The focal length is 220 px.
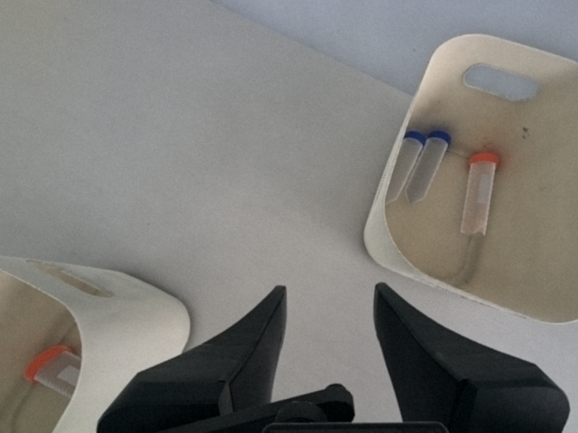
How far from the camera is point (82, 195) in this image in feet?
1.274

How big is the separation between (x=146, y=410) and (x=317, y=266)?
0.265m

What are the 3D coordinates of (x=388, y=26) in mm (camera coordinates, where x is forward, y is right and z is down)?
(284, 142, -261)

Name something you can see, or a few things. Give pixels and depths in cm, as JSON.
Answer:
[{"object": "red capped tube", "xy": [477, 186], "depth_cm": 26.2}, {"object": "blue capped tube", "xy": [433, 150], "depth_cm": 28.0}]

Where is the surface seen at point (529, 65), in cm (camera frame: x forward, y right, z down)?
(18.4, 24.6, -15.5)

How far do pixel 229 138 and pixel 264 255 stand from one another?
196 millimetres

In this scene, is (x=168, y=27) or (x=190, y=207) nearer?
(x=190, y=207)

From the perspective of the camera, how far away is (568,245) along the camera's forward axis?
154 millimetres

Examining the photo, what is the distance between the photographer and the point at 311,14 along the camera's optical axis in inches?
13.60

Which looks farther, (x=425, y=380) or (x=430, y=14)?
(x=430, y=14)

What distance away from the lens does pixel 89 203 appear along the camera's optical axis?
1.257ft

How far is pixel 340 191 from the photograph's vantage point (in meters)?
0.324

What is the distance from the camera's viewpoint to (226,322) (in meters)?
0.306

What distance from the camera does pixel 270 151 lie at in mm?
359

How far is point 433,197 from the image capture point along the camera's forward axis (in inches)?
11.59

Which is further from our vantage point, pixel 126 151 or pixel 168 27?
pixel 168 27

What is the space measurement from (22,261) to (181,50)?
39.3 cm

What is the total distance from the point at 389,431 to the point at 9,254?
52.2 cm
